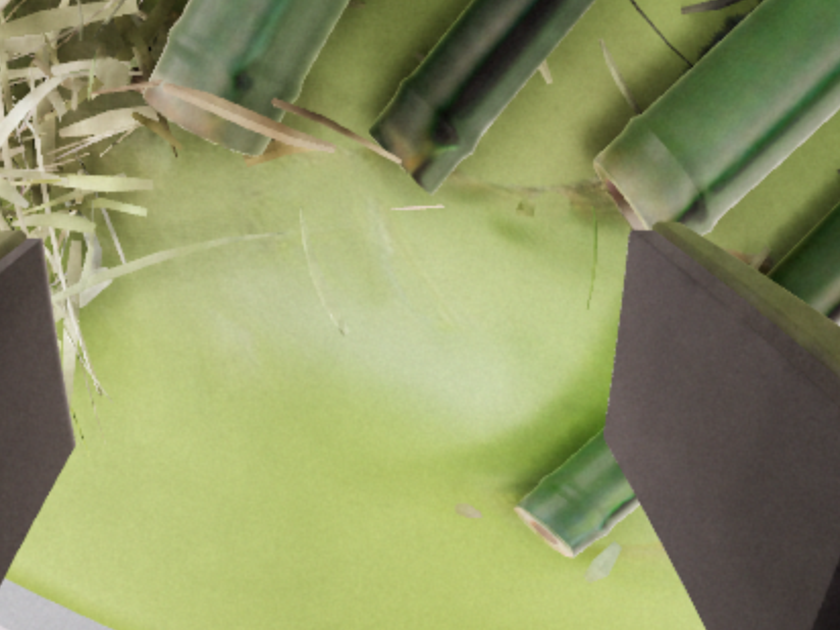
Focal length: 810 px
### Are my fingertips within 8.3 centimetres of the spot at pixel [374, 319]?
no

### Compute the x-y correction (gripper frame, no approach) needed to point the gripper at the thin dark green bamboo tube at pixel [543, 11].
right: 4.5 centimetres, then up: 4.1 centimetres

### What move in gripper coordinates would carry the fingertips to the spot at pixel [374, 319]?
right: 0.9 centimetres, then down: 4.2 centimetres, then forward: 11.6 centimetres

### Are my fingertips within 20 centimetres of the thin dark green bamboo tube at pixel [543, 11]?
yes

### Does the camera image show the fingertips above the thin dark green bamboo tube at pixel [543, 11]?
no

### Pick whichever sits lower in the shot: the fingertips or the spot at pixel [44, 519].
the spot at pixel [44, 519]

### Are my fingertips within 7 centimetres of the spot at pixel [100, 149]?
no

